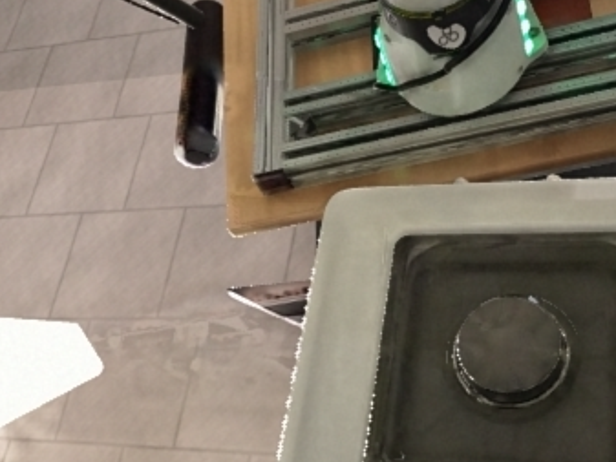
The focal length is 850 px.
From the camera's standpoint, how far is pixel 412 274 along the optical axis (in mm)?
773

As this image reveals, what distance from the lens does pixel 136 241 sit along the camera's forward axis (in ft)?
6.910

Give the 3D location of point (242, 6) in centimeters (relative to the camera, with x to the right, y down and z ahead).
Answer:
(-9.0, -30.7, 118.2)

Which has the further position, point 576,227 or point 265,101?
point 265,101

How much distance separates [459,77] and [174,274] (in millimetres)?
1263

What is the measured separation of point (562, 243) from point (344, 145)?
1.040ft

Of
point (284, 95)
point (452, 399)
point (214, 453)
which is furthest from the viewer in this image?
point (214, 453)

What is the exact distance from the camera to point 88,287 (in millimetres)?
2085

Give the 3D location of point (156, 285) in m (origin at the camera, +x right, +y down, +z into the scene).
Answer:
(-0.361, 0.131, 2.017)

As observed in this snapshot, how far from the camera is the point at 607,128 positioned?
89.4cm

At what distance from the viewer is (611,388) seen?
26.39 inches

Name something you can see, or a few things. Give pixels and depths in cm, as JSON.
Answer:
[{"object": "burner cap", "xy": [492, 357], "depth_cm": 68.5}, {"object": "drip pan", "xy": [406, 417], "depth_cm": 71.6}]

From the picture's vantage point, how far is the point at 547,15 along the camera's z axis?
98.6 centimetres

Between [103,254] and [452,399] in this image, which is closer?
[452,399]

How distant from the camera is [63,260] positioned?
215.9 centimetres

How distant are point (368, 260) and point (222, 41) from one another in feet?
1.698

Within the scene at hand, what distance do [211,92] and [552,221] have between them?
54.3cm

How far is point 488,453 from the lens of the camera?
2.221 ft
